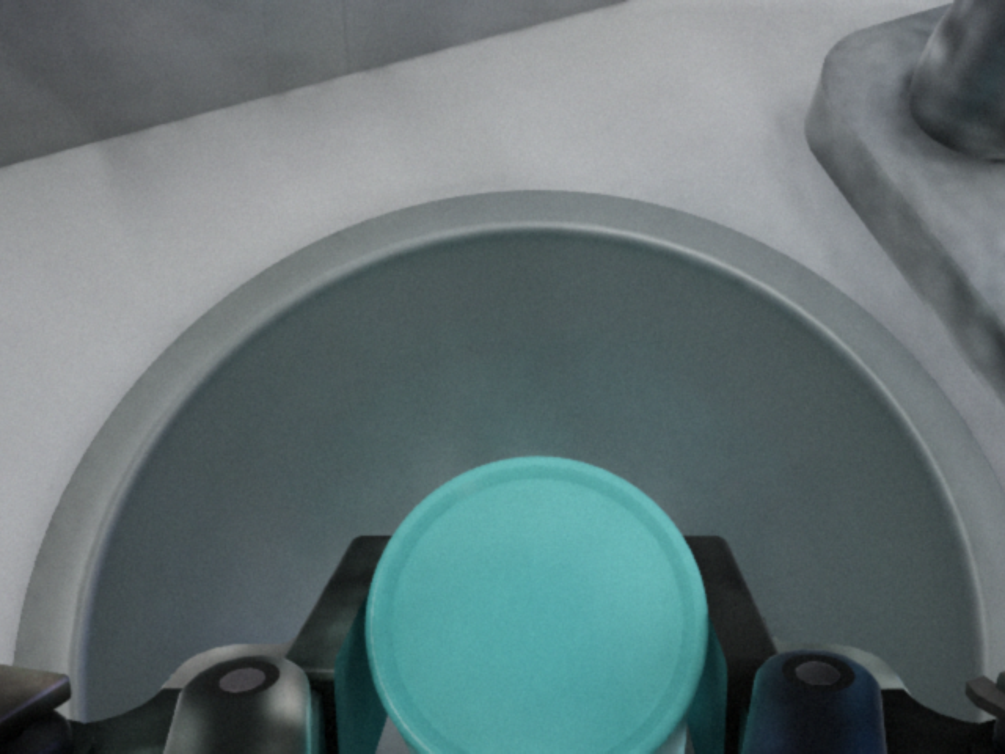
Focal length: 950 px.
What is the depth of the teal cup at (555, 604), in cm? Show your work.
Physical size ≈ 3.9 cm
Opposite edges: (367, 604), (706, 604)
Apparent size = 706 - 367 = 339 px
Depth = focal length * physical size / apparent size = 950 * 3.9 / 339 = 10.9 cm
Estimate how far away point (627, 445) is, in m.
0.221
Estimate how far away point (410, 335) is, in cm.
20.7
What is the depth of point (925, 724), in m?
0.092
